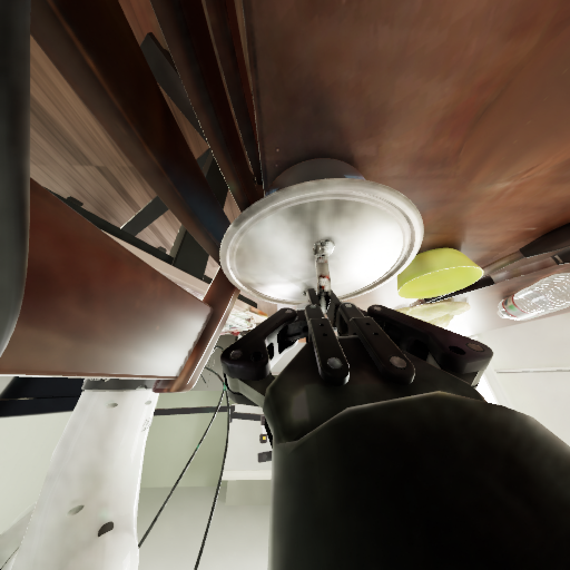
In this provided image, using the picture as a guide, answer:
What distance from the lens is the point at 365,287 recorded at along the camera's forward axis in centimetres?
22.4

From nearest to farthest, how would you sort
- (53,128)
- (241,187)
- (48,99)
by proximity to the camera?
1. (241,187)
2. (48,99)
3. (53,128)

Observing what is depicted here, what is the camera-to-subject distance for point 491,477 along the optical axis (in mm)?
25

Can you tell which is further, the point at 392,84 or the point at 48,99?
the point at 48,99

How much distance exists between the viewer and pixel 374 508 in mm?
26

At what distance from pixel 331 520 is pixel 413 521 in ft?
0.041

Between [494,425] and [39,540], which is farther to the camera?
[39,540]

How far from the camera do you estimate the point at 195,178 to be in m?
0.153

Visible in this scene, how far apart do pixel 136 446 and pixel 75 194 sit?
4.776ft

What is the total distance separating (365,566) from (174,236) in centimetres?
158.5

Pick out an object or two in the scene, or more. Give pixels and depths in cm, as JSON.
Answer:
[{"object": "yellow green bowl", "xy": [433, 264], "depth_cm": 27.1}, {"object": "silver pot lid", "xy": [379, 223], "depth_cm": 13.0}, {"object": "plastic water bottle", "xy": [557, 297], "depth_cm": 34.6}]

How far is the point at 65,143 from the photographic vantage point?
78.2cm

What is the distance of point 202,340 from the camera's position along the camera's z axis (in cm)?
18.3

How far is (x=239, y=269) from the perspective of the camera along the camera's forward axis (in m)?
0.181

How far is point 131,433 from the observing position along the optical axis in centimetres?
27.2

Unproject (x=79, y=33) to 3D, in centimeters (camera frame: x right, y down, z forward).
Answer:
(-9.3, -11.4, 7.8)

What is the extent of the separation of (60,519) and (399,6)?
55.4 centimetres

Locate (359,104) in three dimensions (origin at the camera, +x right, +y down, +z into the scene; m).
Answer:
(0.059, -0.145, 0.137)
